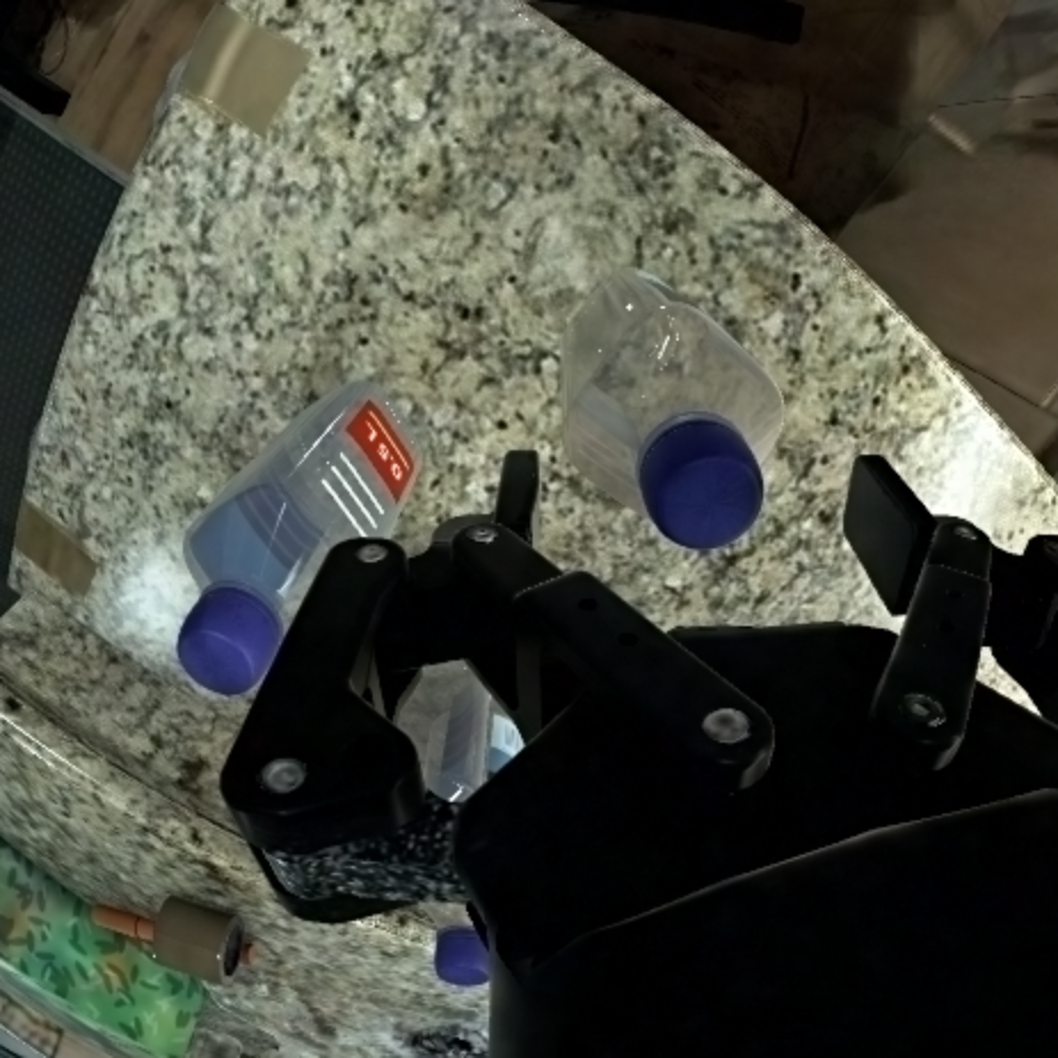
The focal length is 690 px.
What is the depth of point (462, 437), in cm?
34.8
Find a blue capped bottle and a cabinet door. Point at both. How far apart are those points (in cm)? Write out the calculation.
Blue capped bottle: at (659, 357), depth ≈ 19.2 cm
Cabinet door: at (1054, 37), depth ≈ 69.3 cm
Gap in the image plane ≈ 86.6 cm
Depth gap = 69.3 - 19.2 = 50.1 cm
Distance = √(gap in the image plane² + depth gap²) = √(86.6² + 50.1²) = 100.0 cm
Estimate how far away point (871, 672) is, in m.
0.086
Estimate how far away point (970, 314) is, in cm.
61.7
